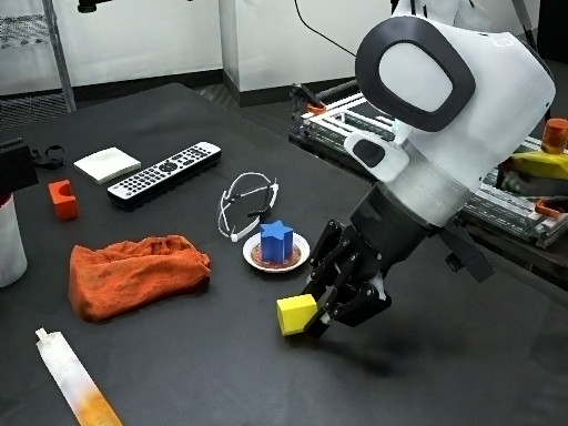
Query: Give the depth of the yellow block at (x=295, y=318) relative to the camera.
Result: Roughly 25.4 in from the viewpoint.
Query: which one is more distant the point at (x=403, y=145) or the clear safety glasses at (x=242, y=184)
Result: The clear safety glasses at (x=242, y=184), by depth.
Query: The remote control at (x=159, y=181) — depth?
Result: 35.8 in or so.
Query: Depth reading at the plate at (x=254, y=251)?
Result: Around 31.1 in.
Query: From the viewpoint of this shot, is the point at (x=205, y=226) under 10 in away? Return a boolean.
Result: False
Query: what's the real distance the plate at (x=254, y=251) to the blue block at (x=276, y=239)
Result: Best guess: 2.1 in.
Query: Can you tell how far the blue block at (x=276, y=239) is from the camera?
Result: Maybe 29.4 in.
